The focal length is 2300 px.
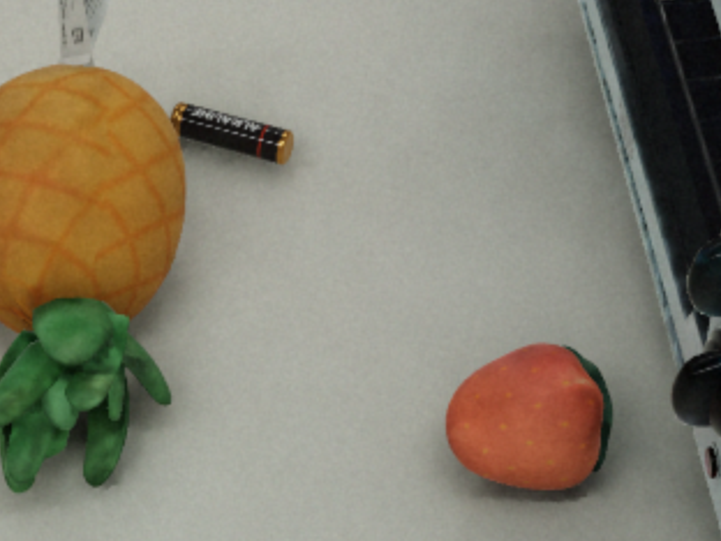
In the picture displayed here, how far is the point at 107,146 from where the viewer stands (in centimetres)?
81.3

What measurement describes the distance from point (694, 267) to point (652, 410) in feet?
0.535

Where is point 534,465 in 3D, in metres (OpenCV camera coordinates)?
(0.058, 0.065, 0.779)

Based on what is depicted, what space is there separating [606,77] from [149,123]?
17.9 centimetres

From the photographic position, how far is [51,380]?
0.783 meters

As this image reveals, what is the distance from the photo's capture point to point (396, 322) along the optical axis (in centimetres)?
85.8

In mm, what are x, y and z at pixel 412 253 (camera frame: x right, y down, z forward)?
(20, -7, 880)

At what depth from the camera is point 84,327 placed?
792 millimetres

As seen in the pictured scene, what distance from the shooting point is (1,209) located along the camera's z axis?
0.803 m

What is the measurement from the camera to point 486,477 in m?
0.788

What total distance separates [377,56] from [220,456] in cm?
21.0

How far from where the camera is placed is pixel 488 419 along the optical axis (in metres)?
0.775

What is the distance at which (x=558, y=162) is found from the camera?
2.986 feet

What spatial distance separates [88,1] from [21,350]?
0.453 feet
